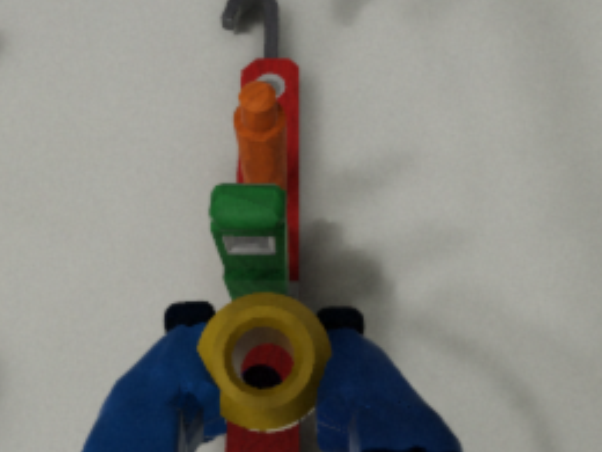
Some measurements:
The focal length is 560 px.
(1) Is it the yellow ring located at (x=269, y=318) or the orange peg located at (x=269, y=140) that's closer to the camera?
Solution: The yellow ring.
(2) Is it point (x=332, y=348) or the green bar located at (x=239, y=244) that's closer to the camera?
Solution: Point (x=332, y=348).
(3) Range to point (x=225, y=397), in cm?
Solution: 10.0 centimeters.
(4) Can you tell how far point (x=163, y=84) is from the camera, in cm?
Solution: 24.8 centimeters.
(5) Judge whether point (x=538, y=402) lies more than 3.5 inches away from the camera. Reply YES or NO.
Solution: YES.
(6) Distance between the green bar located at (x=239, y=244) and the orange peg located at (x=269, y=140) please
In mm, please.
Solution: 39 millimeters.
